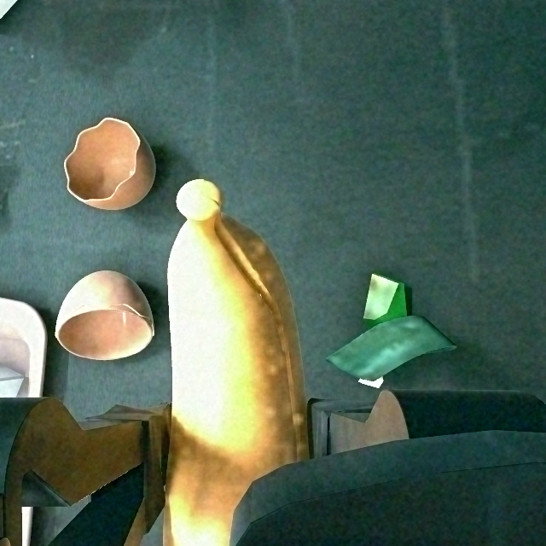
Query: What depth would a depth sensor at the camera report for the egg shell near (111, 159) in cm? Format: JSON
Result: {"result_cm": 28.2}
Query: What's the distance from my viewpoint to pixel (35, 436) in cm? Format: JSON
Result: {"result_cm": 7.2}
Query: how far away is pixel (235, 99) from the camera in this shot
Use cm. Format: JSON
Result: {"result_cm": 27.9}
